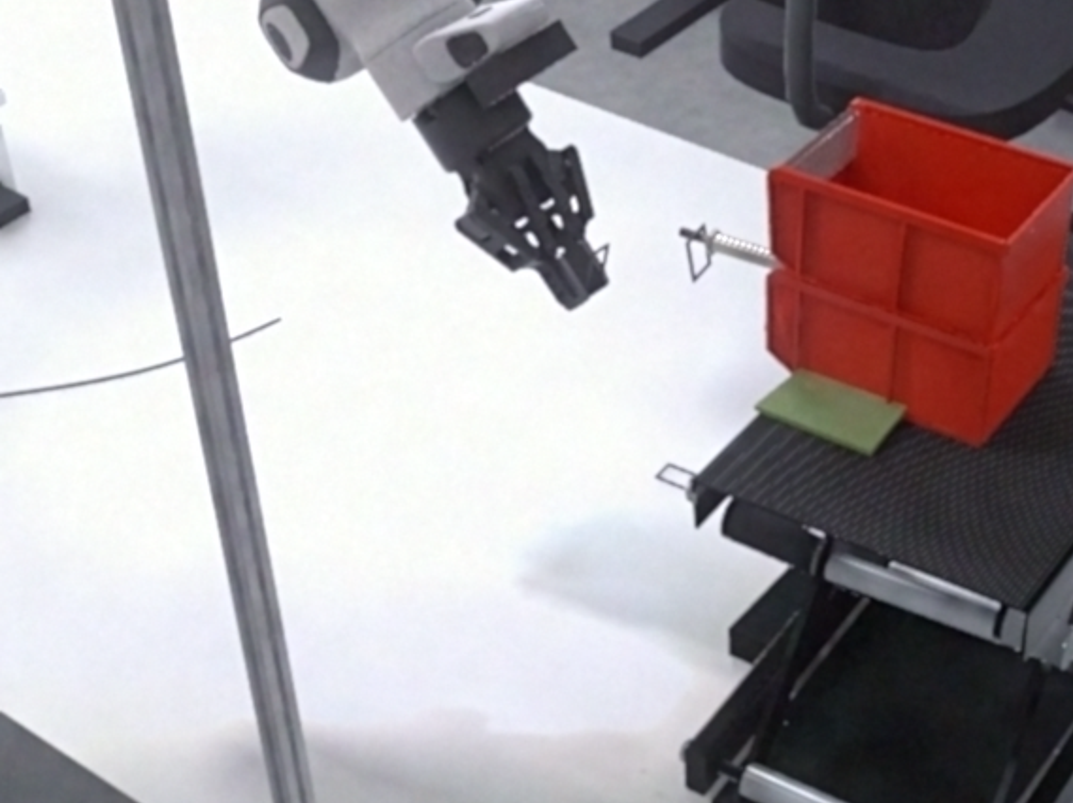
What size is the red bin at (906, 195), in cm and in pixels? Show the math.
Physical span ≈ 19.7 cm
Edge pixels: (767, 173), (1061, 264)
Apparent span = √((1061 - 767)² + (264 - 173)²) = 308 px
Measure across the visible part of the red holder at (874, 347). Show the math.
Physical span ≈ 18.1 cm
Edge pixels: (775, 358), (1051, 354)
Apparent span = √((1051 - 775)² + (358 - 354)²) = 276 px
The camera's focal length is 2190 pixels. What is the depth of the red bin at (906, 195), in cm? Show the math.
Distance from the camera = focal length × physical span / apparent span = 2190 × 19.7 / 308 = 140.1 cm
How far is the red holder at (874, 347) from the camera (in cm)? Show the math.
Distance from the camera = focal length × physical span / apparent span = 2190 × 18.1 / 276 = 143.6 cm
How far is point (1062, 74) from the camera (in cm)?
280.7
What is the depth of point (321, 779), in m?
1.567
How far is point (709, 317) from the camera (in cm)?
198.4
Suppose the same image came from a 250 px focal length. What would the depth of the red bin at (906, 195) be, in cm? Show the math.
Distance from the camera = focal length × physical span / apparent span = 250 × 19.7 / 308 = 16.0 cm
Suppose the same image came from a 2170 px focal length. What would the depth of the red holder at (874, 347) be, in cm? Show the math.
Distance from the camera = focal length × physical span / apparent span = 2170 × 18.1 / 276 = 142.3 cm
